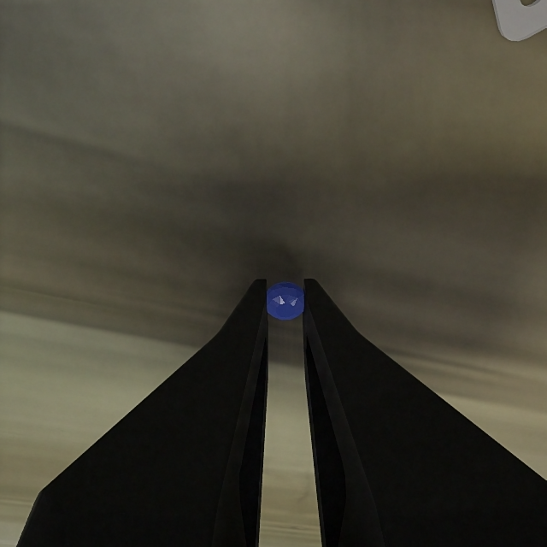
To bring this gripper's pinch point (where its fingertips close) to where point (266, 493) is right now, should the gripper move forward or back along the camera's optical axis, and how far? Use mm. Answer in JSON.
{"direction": "forward", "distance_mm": 80}

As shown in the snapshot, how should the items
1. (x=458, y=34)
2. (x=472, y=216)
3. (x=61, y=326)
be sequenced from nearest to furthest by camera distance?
(x=458, y=34) → (x=472, y=216) → (x=61, y=326)

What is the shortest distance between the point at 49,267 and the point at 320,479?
0.086 meters

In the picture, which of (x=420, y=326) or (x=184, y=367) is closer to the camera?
(x=184, y=367)

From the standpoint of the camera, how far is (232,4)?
0.081 metres

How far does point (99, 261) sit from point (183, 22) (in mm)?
62

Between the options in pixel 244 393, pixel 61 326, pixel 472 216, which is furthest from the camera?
pixel 61 326

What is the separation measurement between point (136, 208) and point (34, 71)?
3.4cm

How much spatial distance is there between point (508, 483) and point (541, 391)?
0.133m

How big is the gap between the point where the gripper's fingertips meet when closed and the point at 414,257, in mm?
36

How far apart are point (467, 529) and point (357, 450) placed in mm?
14

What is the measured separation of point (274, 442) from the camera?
0.172 m

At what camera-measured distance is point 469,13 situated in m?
0.083

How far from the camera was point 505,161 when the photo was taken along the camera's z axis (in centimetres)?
10.2

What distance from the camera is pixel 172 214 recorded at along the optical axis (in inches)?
4.26

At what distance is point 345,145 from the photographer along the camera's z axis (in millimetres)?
98

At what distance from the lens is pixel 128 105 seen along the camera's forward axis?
9.2 cm

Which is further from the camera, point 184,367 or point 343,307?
point 343,307

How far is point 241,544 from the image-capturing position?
0.064 meters

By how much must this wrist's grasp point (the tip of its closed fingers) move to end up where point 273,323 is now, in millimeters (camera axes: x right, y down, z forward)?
(-3, 9, 14)

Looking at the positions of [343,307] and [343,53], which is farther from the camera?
[343,307]

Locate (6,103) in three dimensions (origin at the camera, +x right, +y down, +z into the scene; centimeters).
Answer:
(-5.5, -3.5, 9.1)

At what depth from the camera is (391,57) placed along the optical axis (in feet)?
0.287

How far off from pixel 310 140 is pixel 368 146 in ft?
0.043

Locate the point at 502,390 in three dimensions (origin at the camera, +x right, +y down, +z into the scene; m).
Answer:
(0.080, 0.041, 0.155)

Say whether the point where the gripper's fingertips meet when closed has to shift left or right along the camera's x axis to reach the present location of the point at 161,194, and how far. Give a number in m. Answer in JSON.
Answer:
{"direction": "left", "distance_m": 0.030}

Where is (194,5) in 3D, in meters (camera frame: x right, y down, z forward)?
(-0.014, -0.049, 0.081)
